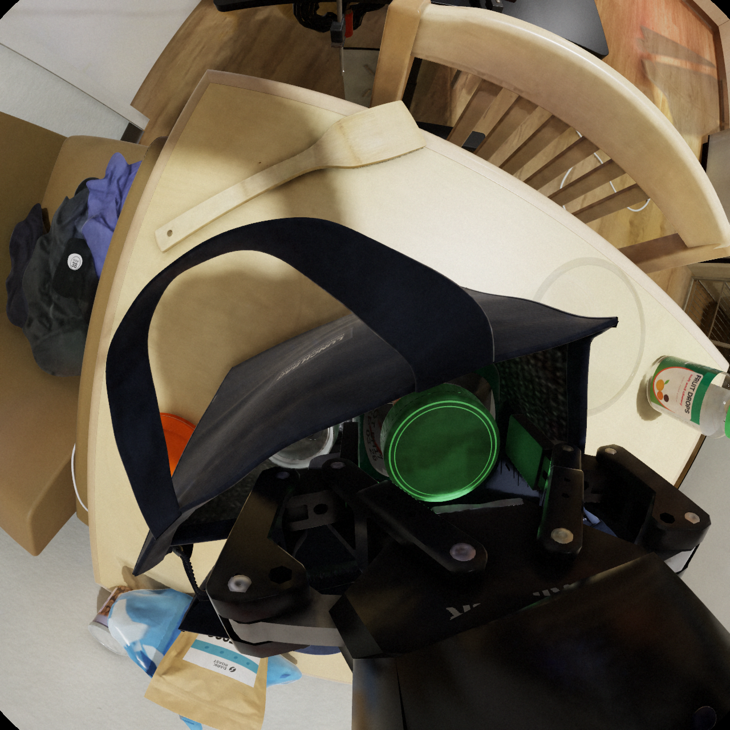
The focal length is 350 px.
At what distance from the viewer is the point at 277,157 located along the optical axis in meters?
0.30

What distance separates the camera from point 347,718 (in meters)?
0.43

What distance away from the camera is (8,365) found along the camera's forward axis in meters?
0.49

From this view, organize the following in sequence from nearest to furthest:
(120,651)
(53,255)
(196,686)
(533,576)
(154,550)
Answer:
(533,576)
(154,550)
(196,686)
(120,651)
(53,255)

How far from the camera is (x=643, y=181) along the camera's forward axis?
0.27m

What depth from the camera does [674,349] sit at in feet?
1.16

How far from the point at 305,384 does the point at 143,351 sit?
7.7cm

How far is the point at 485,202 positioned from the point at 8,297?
107.4 centimetres

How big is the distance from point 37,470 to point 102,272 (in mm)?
379

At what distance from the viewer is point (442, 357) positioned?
86 millimetres

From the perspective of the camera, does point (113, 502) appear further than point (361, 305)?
Yes

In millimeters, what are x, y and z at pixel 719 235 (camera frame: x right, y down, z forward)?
(410, -150, 229)

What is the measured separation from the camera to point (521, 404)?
0.614 ft

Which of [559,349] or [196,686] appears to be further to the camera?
[196,686]

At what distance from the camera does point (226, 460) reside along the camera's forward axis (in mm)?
123

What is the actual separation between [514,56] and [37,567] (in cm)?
110.0

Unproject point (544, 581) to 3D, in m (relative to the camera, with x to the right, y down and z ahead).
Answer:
(0.041, 0.049, 0.061)
